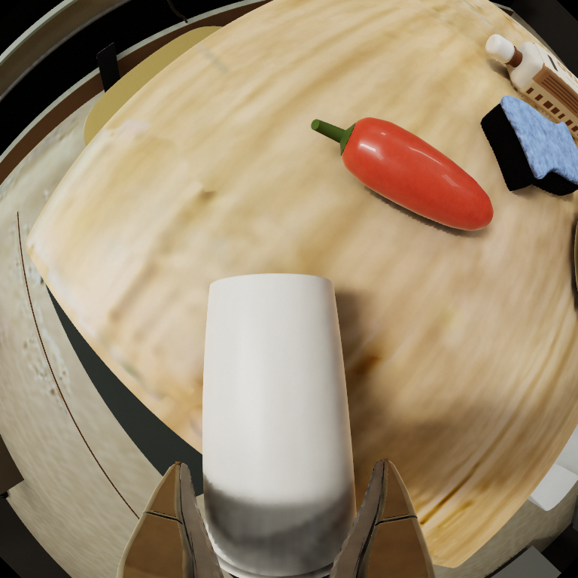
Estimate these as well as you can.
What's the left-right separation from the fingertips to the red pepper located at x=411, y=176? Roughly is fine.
Seen from the wrist camera, the red pepper located at x=411, y=176 is offset from the fingertips by 3in right.
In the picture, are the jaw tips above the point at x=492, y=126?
No.
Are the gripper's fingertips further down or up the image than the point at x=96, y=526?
In the image, the gripper's fingertips appear further up.
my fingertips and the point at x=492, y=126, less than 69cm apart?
yes
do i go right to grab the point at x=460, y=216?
yes
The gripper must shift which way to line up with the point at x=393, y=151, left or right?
To grasp the point at x=393, y=151, the jaws have to slide right.
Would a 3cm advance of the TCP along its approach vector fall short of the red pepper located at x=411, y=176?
no
